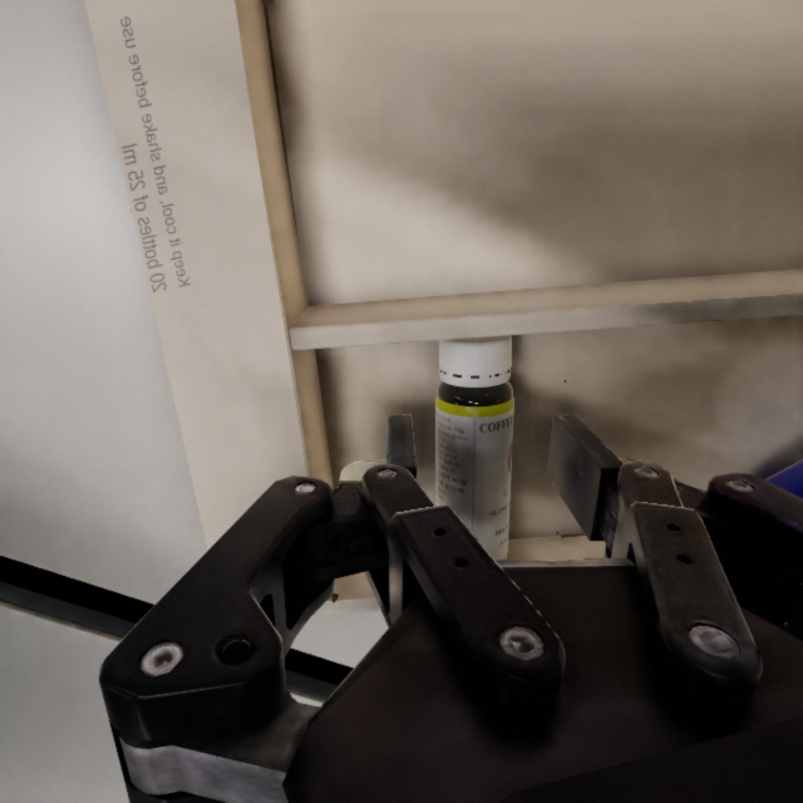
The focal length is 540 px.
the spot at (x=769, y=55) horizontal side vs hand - Right.
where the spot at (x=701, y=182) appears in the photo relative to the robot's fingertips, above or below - Above.
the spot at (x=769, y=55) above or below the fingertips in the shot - Above.
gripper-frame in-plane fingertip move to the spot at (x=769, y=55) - To line the gripper up with the spot at (x=769, y=55) in its own frame, it should move 8 centimetres to the right and 11 centimetres up.
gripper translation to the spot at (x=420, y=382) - 2 centimetres to the left, 2 centimetres up and 1 centimetre forward.
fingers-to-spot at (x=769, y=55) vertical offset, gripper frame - 11 centimetres up.
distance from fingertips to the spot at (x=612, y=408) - 5 centimetres.
